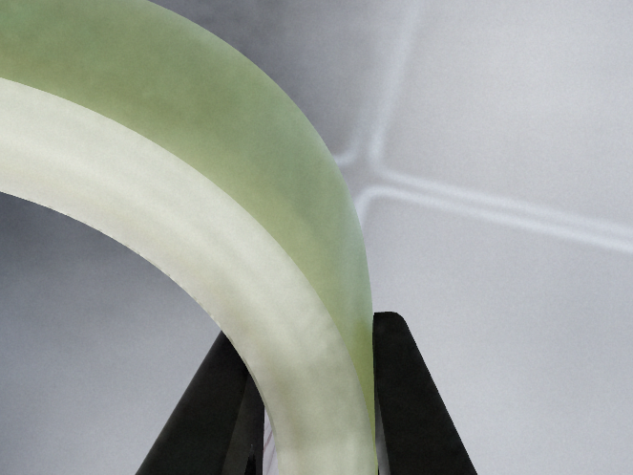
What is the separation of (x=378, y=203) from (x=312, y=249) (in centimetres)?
9.5

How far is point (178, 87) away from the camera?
0.108 meters

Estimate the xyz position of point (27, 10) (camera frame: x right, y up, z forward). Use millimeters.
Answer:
(-31, 25, 111)

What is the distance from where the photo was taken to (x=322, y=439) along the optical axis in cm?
10.5

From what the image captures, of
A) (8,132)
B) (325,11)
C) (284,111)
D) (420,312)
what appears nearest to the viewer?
(8,132)

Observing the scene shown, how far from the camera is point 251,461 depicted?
4.41 inches

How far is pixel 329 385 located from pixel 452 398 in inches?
4.66

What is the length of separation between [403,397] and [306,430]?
1.2 cm

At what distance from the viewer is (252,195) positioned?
0.099 metres

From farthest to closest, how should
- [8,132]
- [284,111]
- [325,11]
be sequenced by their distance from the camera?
[325,11], [284,111], [8,132]

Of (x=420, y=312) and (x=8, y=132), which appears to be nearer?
(x=8, y=132)

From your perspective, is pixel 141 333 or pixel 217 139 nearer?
pixel 217 139

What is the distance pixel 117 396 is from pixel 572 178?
4.20 inches

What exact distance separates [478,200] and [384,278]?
0.025m

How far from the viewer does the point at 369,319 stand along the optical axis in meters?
0.121

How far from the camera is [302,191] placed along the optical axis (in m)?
0.113

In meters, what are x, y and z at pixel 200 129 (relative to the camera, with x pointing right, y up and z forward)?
(-0.012, 0.011, 0.102)

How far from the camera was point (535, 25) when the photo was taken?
0.181 meters

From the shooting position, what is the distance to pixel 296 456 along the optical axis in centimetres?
10.6

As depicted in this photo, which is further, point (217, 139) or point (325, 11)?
point (325, 11)

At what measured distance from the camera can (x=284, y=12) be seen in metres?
0.183

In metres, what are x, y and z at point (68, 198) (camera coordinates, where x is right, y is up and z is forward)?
(-0.023, 0.004, 0.095)

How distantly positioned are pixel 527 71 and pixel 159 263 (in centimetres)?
10.8
